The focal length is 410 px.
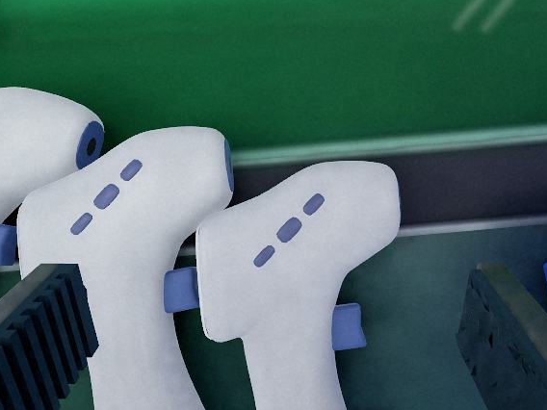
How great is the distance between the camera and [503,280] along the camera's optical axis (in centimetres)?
8.5

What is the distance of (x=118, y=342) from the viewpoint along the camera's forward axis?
0.16 meters

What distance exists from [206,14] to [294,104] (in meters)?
0.07

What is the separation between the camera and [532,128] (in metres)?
0.21

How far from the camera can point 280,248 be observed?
0.16m

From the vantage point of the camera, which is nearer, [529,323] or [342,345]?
[529,323]

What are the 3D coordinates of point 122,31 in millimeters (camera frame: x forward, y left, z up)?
(235, 82, 96)

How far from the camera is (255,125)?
22.0 cm

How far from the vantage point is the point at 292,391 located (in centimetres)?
15.4

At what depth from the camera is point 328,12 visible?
8.95 inches

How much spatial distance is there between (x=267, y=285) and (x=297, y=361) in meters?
0.03

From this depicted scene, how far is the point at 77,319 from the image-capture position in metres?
0.10

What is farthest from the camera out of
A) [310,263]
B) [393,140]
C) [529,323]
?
[393,140]

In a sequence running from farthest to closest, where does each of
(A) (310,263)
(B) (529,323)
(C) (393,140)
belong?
(C) (393,140), (A) (310,263), (B) (529,323)

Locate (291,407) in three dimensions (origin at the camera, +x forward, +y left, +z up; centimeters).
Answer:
(15.3, -0.7, -7.5)

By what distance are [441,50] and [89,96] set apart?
0.19 meters

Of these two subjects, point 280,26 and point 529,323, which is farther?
point 280,26

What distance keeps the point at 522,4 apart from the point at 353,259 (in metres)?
0.18

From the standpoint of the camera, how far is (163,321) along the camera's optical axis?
0.17 meters

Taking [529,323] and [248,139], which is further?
[248,139]

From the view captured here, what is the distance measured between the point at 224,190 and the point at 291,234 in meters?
0.04

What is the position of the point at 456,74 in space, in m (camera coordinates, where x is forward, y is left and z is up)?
(0.216, -0.099, 0.070)

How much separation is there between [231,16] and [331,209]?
135mm
